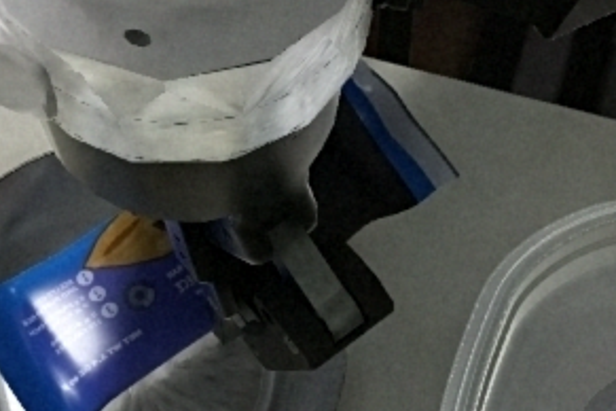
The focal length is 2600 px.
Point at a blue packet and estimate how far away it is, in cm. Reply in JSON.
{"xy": [123, 312], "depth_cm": 72.7}
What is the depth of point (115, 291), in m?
0.728
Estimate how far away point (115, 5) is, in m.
0.499
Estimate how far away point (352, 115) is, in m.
0.744
